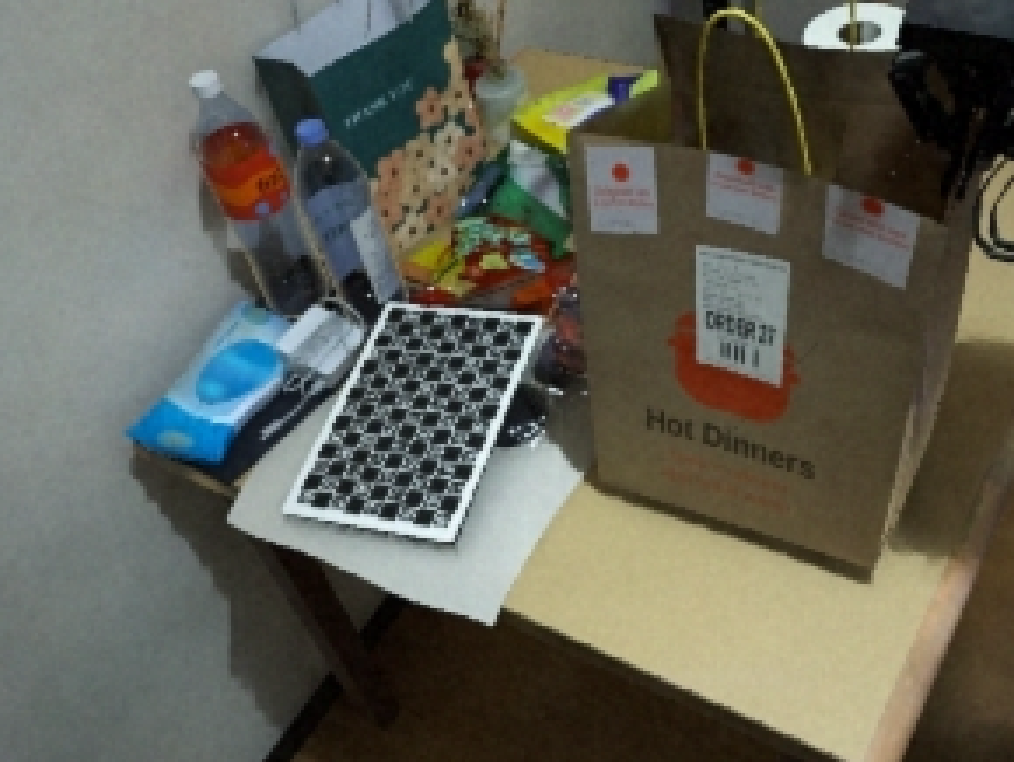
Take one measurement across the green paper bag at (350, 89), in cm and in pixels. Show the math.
Physical size ≈ 23.8 cm
Edge pixels: (273, 111), (460, 59)
Size in pixels = √((460 − 273)² + (111 − 59)²) = 194 px
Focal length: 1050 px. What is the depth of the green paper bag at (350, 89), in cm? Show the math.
Depth = focal length × physical size / size in pixels = 1050 × 23.8 / 194 = 128.8 cm
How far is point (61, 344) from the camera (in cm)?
113.7
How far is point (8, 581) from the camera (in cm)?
118.1
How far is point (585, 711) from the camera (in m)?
1.772
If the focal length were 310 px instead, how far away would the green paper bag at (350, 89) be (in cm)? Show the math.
Depth = focal length × physical size / size in pixels = 310 × 23.8 / 194 = 38.0 cm
